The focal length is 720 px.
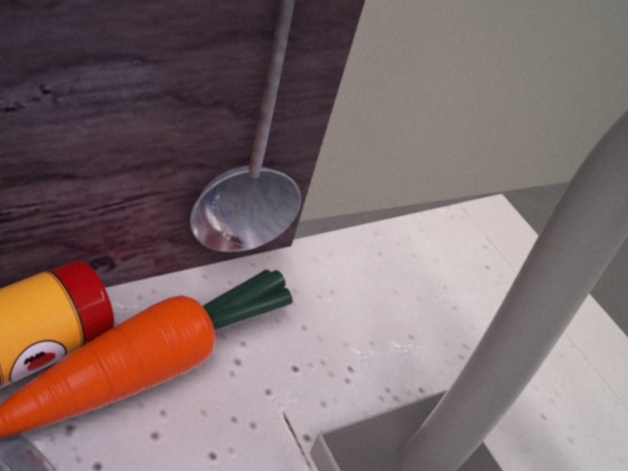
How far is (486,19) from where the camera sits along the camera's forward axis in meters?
1.03

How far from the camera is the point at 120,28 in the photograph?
0.23 metres

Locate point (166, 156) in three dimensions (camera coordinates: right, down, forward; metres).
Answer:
(-0.057, -0.031, 0.280)

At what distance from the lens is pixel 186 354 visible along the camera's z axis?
27.7 cm

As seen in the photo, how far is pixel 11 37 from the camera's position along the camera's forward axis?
216 mm

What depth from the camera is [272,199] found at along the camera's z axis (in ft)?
1.03

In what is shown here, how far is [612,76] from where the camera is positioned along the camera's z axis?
1247 millimetres

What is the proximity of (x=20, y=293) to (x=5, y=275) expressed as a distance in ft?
0.08

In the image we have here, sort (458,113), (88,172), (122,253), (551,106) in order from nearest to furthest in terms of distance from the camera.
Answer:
1. (88,172)
2. (122,253)
3. (458,113)
4. (551,106)

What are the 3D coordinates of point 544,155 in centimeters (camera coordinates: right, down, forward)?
(42.1, -14.6, 133.8)

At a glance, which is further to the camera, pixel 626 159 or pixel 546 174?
pixel 546 174

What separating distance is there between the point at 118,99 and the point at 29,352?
9.7 cm

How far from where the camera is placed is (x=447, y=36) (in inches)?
40.09

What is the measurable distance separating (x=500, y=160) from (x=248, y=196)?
1048 millimetres

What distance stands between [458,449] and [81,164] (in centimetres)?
16.6

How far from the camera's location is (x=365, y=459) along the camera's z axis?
27.0 centimetres

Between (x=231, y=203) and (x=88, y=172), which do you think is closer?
(x=88, y=172)
